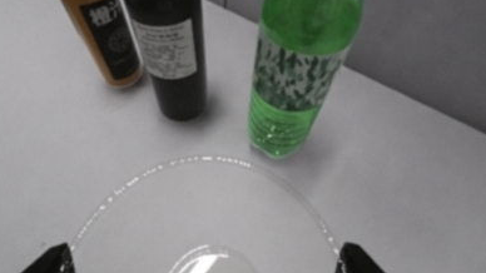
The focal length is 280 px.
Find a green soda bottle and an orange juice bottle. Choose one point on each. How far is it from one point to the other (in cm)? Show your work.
Green soda bottle: at (320, 3), depth ≈ 14.6 cm
Orange juice bottle: at (82, 3), depth ≈ 25.2 cm
Offset across the image ≈ 17.8 cm
Depth offset = 25.2 − 14.6 = 10.6 cm
Total distance = √(offset across the image² + depth offset²) = √(17.8² + 10.6²) = 20.7 cm
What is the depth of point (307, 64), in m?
0.172
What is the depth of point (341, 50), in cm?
16.8
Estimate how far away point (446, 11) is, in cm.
26.3
